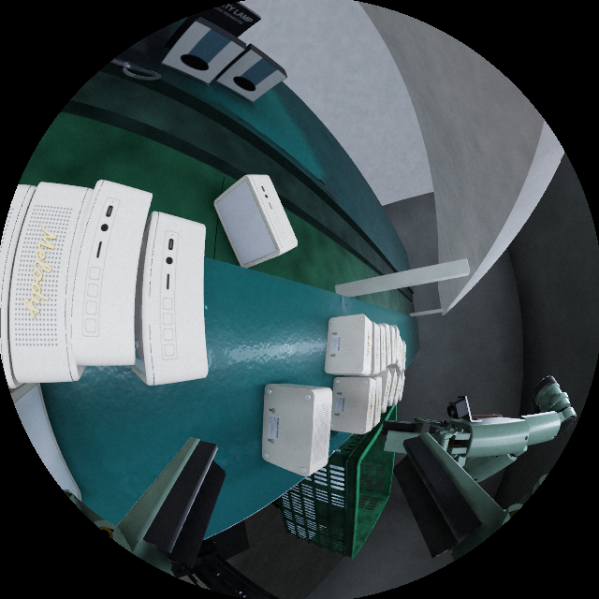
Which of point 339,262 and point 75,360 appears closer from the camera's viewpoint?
point 75,360

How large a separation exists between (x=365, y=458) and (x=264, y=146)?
1.348 m

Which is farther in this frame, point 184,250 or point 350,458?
point 350,458

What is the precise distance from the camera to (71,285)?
0.076 meters

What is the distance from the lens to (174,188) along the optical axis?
0.266 metres

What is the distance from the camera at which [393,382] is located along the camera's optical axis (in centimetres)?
64.4

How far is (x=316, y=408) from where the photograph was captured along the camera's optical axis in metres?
0.264

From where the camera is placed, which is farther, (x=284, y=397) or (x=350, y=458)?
(x=350, y=458)

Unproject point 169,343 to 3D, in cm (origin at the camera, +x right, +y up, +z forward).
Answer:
(-9.6, -3.3, 13.2)

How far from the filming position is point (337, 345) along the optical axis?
1.585 feet

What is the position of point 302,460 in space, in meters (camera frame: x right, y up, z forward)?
(0.005, -0.231, 0.240)

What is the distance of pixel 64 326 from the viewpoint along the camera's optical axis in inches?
2.71

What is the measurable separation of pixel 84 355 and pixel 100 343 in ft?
0.049

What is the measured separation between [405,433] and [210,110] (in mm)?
657

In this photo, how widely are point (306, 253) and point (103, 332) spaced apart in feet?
1.665

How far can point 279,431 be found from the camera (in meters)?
0.279

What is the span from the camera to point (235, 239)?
0.341 metres
